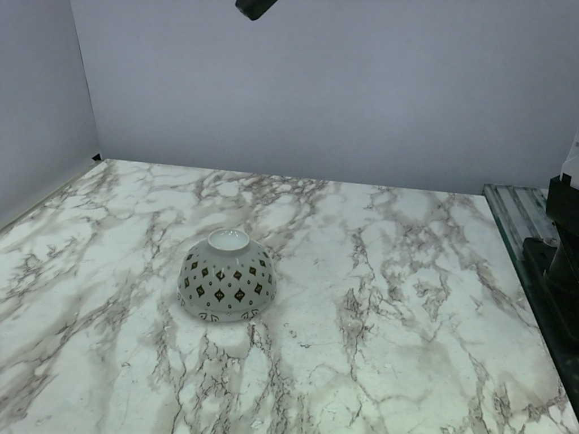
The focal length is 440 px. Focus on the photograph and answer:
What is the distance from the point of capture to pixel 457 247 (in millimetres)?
624

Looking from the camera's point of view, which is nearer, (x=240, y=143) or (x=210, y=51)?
(x=210, y=51)

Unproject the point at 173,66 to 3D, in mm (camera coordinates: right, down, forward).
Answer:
(-211, -272, 804)

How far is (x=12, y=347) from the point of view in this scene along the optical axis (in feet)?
1.478

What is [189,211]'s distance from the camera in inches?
27.44

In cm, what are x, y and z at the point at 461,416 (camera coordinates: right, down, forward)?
(15.2, 17.7, 39.3)

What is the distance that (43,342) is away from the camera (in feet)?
1.498

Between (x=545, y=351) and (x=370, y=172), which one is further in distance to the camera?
(x=370, y=172)

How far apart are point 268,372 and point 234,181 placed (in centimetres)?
42.9

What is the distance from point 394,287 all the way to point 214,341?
22.6 centimetres

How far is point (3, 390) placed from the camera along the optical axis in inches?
16.00

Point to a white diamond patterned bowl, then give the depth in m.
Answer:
(240, 267), 0.482 m

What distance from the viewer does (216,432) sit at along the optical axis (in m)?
0.375

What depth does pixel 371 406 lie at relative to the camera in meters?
0.400

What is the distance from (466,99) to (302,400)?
0.573m

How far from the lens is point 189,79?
81.0 centimetres

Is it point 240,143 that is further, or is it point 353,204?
point 240,143

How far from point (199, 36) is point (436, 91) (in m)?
0.416
